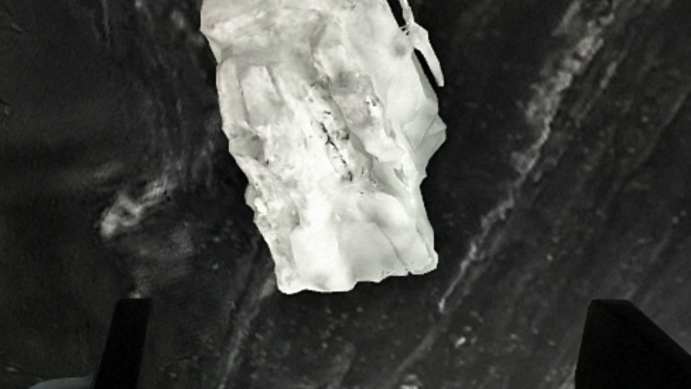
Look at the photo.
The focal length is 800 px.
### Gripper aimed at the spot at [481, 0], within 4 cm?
No

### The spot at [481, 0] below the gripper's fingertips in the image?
No

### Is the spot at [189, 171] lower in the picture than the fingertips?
No

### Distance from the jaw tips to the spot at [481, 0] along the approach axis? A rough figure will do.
12 cm

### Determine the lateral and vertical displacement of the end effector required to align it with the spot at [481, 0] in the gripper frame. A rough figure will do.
Right 6 cm, then up 5 cm

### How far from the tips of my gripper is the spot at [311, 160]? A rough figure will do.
8 cm

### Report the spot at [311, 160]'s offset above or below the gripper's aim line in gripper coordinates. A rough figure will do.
Up 1 cm

